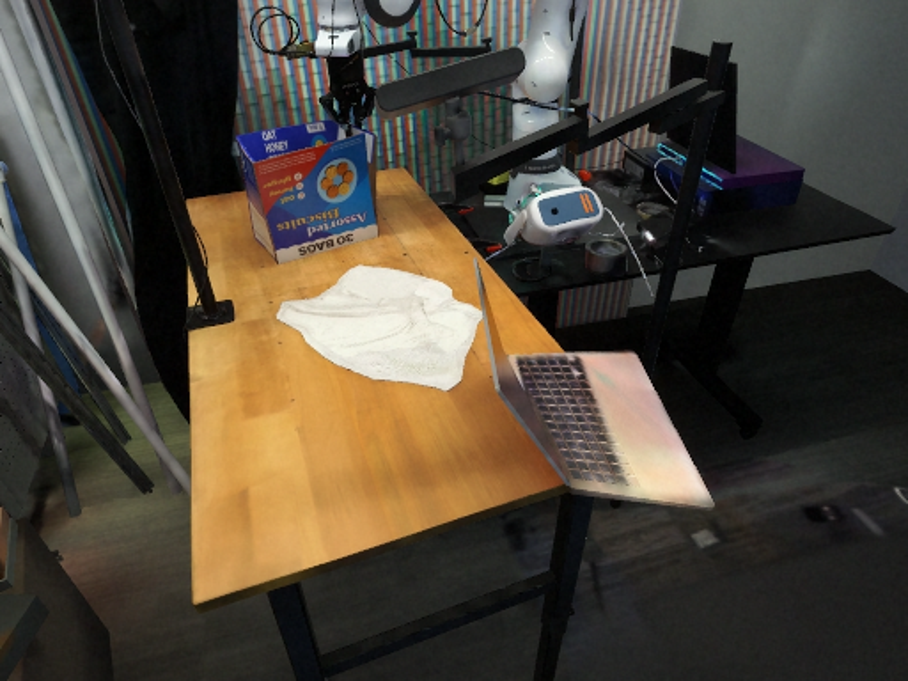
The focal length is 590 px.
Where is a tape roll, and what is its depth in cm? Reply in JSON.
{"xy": [609, 261], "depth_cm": 132.8}
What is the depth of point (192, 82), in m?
1.496
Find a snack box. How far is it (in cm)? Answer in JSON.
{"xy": [327, 206], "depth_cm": 124.3}
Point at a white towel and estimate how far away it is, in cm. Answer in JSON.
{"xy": [428, 341], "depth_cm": 100.9}
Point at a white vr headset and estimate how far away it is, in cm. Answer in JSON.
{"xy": [571, 219], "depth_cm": 120.1}
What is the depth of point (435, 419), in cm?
86.4
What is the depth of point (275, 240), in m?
1.218
